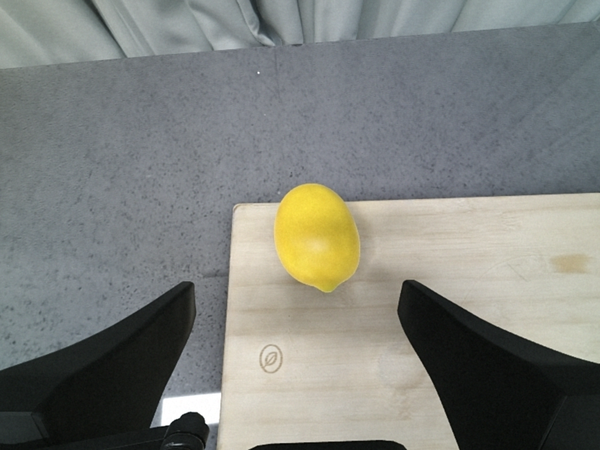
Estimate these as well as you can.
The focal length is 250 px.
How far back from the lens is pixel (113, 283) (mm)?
Estimated at 236 mm.
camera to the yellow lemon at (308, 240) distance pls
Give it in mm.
Around 165 mm.
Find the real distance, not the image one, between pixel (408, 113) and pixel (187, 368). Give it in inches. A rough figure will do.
My estimate is 14 in.
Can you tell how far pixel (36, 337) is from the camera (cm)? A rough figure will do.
Pixel (36, 337) sits about 22 cm away.
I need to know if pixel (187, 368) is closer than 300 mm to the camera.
yes
